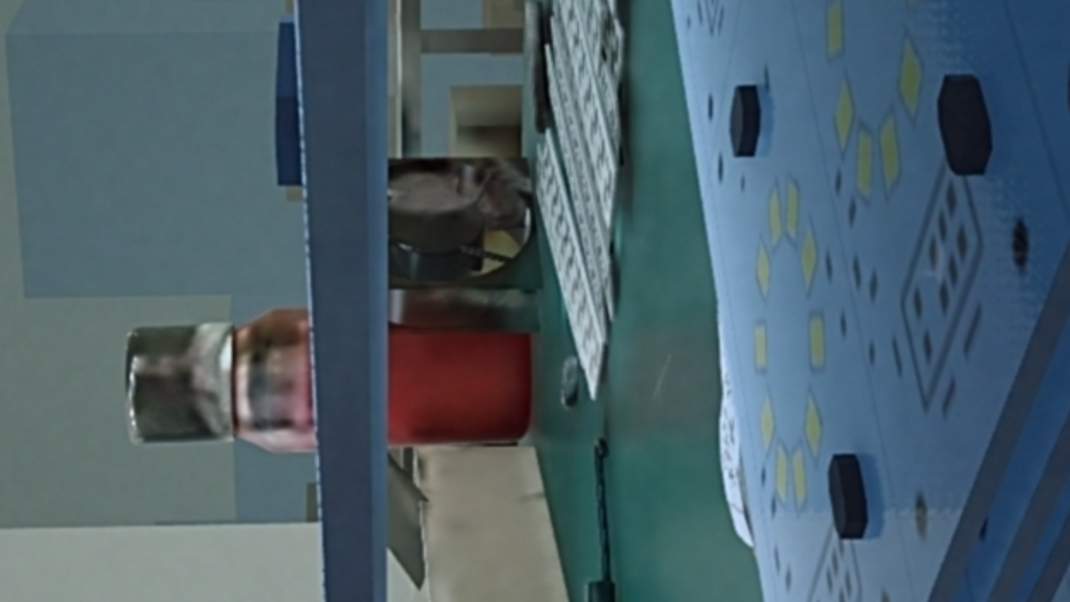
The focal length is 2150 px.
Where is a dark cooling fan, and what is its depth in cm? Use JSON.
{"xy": [448, 254], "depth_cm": 123.7}
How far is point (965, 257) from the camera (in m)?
0.10
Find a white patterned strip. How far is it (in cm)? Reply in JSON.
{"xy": [567, 223], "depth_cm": 104.6}
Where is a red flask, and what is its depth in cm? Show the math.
Position in the image: (235, 382)
Edges: (220, 322), (220, 441)
Size in the image = 441 − 322 = 119 px
Real size ≈ 7.3 cm
Depth = focal length × real size / size in the image = 2150 × 7.3 / 119 = 131.9 cm
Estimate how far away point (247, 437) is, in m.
1.31
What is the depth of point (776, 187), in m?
0.15
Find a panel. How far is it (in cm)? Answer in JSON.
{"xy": [342, 206], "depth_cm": 4.4}
